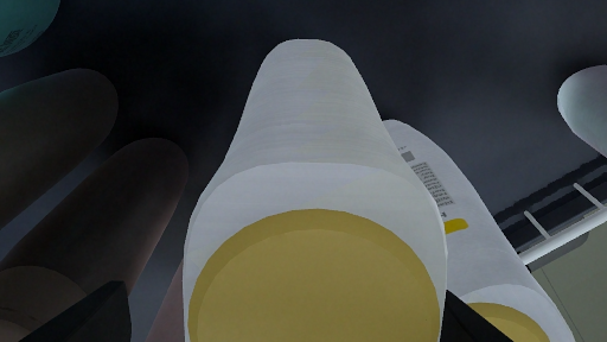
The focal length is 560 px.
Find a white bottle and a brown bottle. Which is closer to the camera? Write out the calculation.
White bottle: pixel (310, 146), depth ≈ 9.2 cm
Brown bottle: pixel (95, 239), depth ≈ 18.5 cm
Comparison: 9.2 < 18.5
Answer: white bottle
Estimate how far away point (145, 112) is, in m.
0.302
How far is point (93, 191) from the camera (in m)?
0.218
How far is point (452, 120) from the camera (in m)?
0.305
